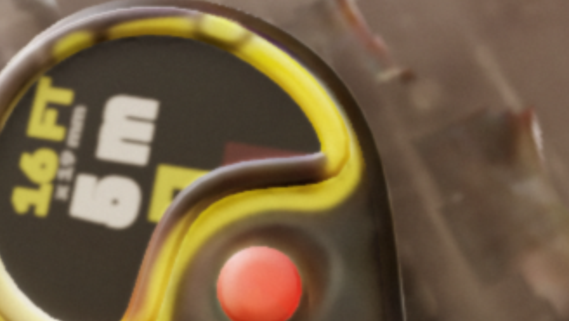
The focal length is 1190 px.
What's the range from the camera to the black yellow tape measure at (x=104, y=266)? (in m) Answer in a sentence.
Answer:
Relative to the camera, the black yellow tape measure at (x=104, y=266) sits at a depth of 0.180 metres.
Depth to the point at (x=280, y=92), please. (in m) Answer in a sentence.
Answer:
The depth of the point at (x=280, y=92) is 0.189 metres.
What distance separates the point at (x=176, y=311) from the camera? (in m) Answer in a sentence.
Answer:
From the viewpoint of this photo, the point at (x=176, y=311) is 0.179 metres away.
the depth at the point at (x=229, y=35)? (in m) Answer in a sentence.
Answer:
The point at (x=229, y=35) lies at roughly 0.190 metres from the camera.
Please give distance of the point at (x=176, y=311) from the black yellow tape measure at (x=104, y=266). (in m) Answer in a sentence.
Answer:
Measured in 3D, the distance from the point at (x=176, y=311) to the black yellow tape measure at (x=104, y=266) is 0.013 metres.
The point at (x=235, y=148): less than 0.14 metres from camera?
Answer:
no
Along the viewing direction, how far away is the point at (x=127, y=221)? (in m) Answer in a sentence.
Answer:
Relative to the camera, the point at (x=127, y=221) sits at a depth of 0.182 metres.
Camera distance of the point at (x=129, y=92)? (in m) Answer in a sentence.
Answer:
From the lens, the point at (x=129, y=92) is about 0.188 metres away.
